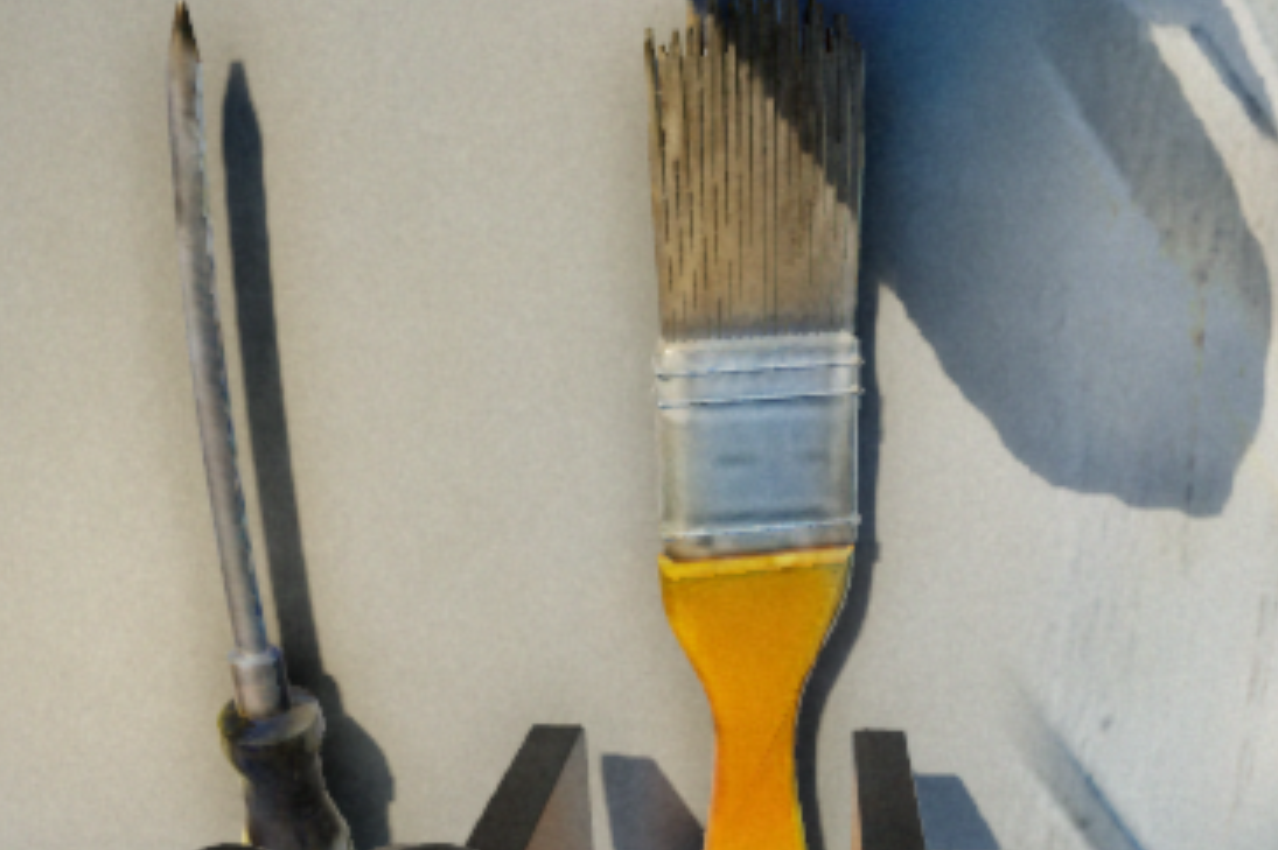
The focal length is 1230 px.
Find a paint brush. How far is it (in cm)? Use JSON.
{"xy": [768, 222], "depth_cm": 15.2}
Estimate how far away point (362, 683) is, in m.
0.16
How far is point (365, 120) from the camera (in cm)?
14.9
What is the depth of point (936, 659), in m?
0.18
